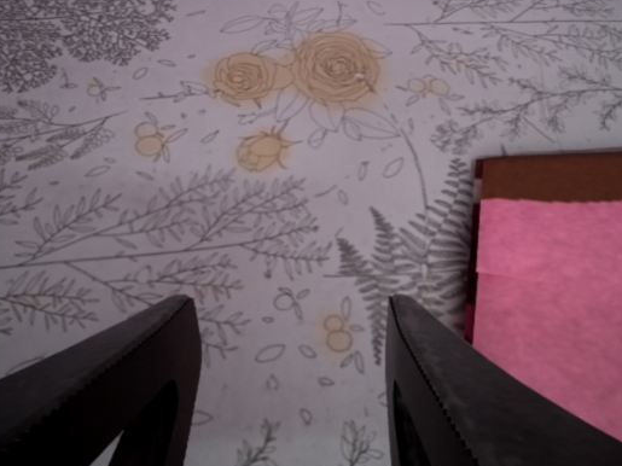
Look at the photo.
The z-distance from the camera to the surface at (517, 16) is 24 cm.
The z-distance from the camera to the surface at (488, 34) is 23 cm.
The z-distance from the camera to the surface at (587, 168) is 18 cm.
The z-distance from the camera to the surface at (263, 379) is 16 cm.
